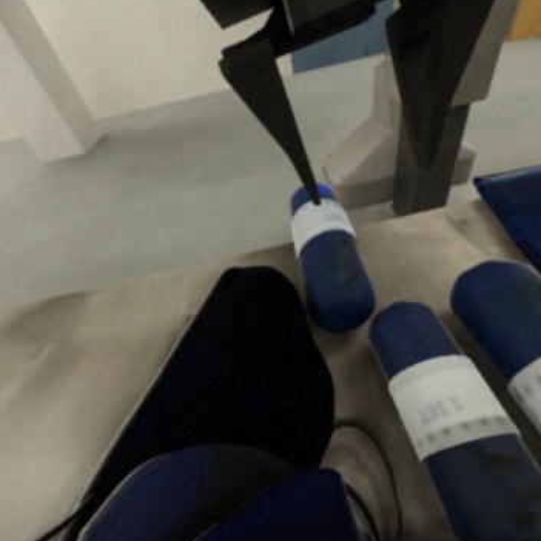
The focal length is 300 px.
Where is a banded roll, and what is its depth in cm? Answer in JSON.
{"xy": [493, 461], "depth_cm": 11.0}
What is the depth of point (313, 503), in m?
0.106
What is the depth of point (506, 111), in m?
1.843
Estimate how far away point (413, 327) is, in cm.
15.2
